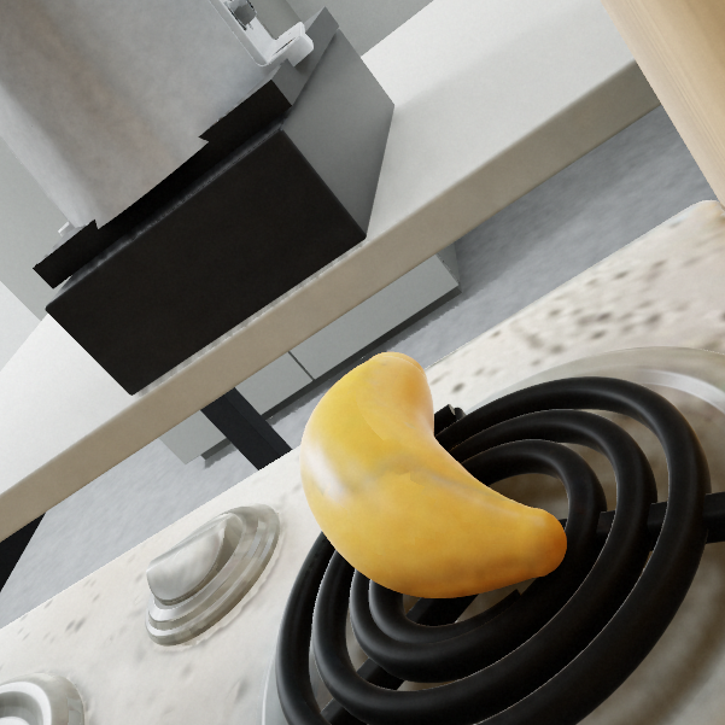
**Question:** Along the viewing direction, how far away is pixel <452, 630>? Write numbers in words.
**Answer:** One hundred fifty-nine millimetres.

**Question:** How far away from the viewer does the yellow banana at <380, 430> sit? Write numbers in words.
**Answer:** One hundred seventy-three millimetres.

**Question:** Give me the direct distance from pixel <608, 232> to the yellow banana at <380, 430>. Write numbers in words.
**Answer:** One thousand nine hundred eight millimetres.

